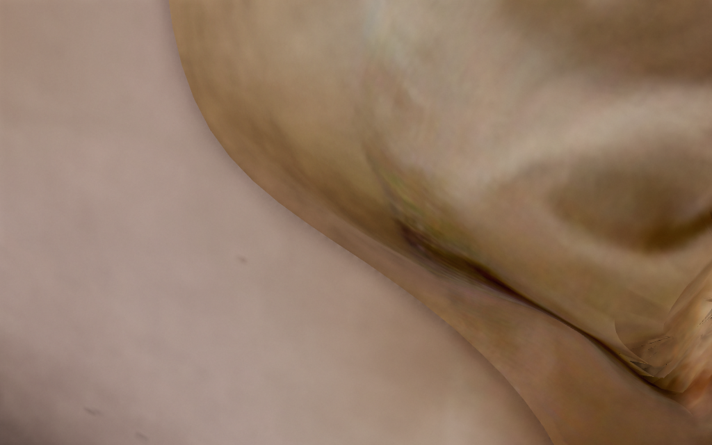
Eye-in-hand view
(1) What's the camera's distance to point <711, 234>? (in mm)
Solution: about 123 mm
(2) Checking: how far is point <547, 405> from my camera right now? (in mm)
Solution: about 197 mm
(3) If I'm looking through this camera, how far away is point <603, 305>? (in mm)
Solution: about 121 mm
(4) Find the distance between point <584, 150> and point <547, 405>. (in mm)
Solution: about 106 mm
